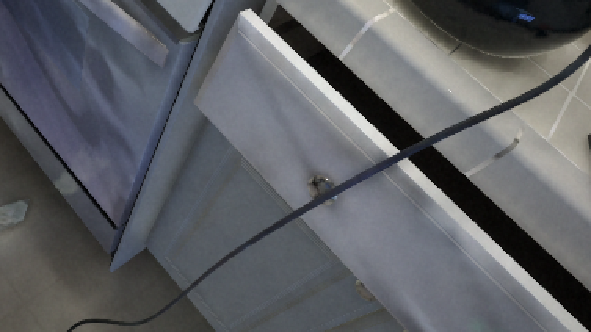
### Estimate the camera's range to the oven range at (38, 143). I need it in millimeters. Format: JSON
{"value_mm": 869}

### please estimate depth for the surface at (22, 274)
I need it in millimeters. Format: JSON
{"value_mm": 935}

### Report the point-to-point distance between the surface at (536, 265) and the tissue at (3, 216). I need it in millimeters. Format: JSON
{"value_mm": 1080}

### Determine whether the surface at (489, 281) or the tissue at (3, 216) is closer to the camera. Format: JSON
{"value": "surface at (489, 281)"}

### Can you see whether the surface at (248, 315) or the surface at (308, 85) is farther from the camera? Format: JSON
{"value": "surface at (248, 315)"}

### How far into the scene is the surface at (270, 169), counting from the camera (millimeters)? Format: JSON
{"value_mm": 491}

### Of the two, the surface at (552, 61) and the surface at (536, 265), which is closest to the camera? Format: JSON
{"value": "surface at (552, 61)"}

